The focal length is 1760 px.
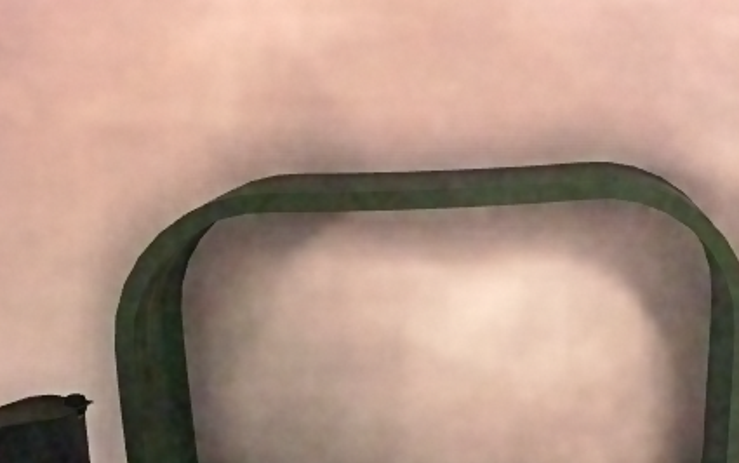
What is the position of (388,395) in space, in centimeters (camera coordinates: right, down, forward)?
(0.2, 1.4, 14.9)

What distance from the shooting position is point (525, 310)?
148 millimetres

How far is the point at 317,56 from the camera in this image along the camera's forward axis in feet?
0.481

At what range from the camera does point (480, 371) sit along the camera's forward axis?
0.148m

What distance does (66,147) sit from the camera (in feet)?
0.490

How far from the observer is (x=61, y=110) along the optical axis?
149mm

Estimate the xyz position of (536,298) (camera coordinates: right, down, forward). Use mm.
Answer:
(14, 6, 147)

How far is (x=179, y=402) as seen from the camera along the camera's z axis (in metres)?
0.146

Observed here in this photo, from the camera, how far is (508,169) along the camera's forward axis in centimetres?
14.3

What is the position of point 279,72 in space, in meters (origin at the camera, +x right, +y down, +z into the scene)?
(-0.007, -0.013, 0.147)

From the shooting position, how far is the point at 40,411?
0.123 meters

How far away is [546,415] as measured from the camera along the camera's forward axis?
14.8cm
